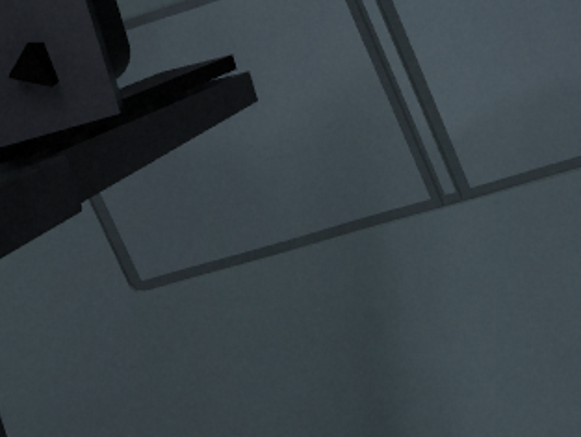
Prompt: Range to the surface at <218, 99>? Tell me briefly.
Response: Around 263 mm.

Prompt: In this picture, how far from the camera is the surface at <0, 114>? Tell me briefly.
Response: Estimated at 168 mm.

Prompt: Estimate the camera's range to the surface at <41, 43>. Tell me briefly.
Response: Somewhere near 166 mm.

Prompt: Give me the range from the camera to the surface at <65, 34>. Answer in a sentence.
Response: Its depth is about 166 mm.

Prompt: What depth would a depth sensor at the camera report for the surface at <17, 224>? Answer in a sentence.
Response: It's about 221 mm away.

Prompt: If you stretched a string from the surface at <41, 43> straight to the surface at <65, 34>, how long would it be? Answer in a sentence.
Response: My estimate is 2 mm.

